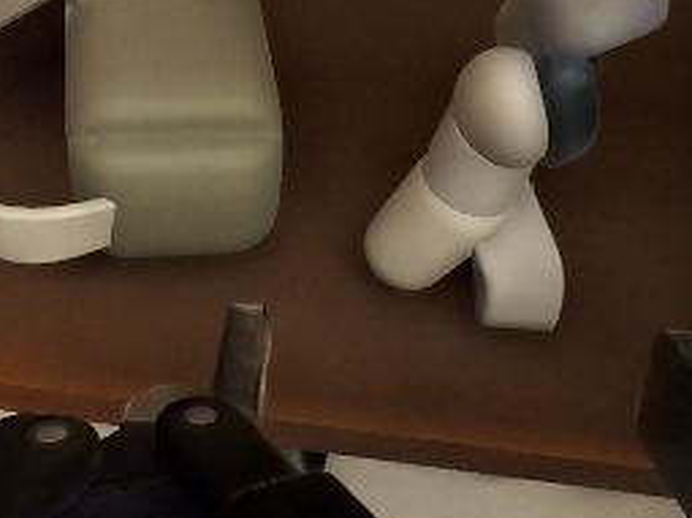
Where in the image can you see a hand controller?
(449, 185)

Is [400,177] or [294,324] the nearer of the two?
[294,324]

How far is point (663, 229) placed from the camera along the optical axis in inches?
14.75

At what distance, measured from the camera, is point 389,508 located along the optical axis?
838 millimetres

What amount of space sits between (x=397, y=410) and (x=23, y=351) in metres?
0.125

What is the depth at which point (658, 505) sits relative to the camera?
2.882 feet

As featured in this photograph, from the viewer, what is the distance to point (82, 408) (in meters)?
0.297

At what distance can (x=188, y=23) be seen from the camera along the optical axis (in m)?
0.295

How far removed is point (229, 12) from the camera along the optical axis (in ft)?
0.993

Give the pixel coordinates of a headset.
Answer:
(161,23)

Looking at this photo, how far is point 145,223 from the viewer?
0.945ft

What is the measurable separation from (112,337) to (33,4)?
0.110 m

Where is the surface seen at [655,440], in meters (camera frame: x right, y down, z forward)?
(0.053, 0.031, 0.162)

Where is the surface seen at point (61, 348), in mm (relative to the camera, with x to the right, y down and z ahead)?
(-95, 30, 301)

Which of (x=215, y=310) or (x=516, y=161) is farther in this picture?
(x=215, y=310)

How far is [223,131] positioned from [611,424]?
0.159 metres

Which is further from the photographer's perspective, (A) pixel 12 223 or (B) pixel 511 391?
(B) pixel 511 391

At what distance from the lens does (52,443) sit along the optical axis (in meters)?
0.108

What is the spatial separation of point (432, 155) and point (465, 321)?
2.68 inches
